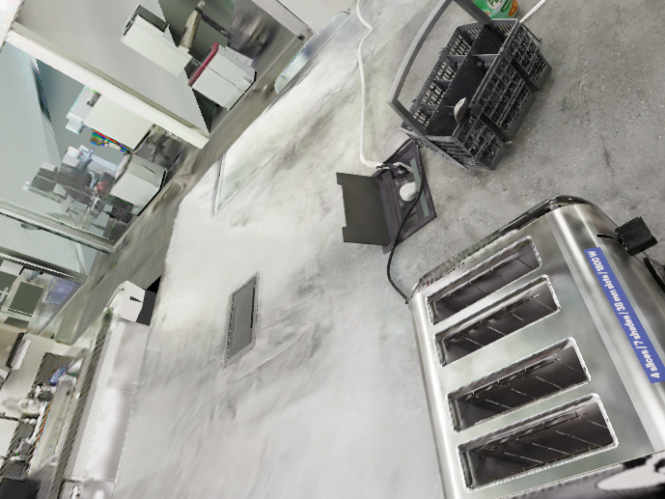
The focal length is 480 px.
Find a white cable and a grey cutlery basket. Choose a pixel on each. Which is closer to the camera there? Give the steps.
White cable: pixel (364, 22), depth ~ 144.3 cm
Grey cutlery basket: pixel (512, 72), depth ~ 77.3 cm
Comparison: 77.3 < 144.3
Closer to the camera: grey cutlery basket
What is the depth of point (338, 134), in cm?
129.4
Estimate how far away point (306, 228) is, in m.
1.202
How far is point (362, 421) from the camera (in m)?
0.791
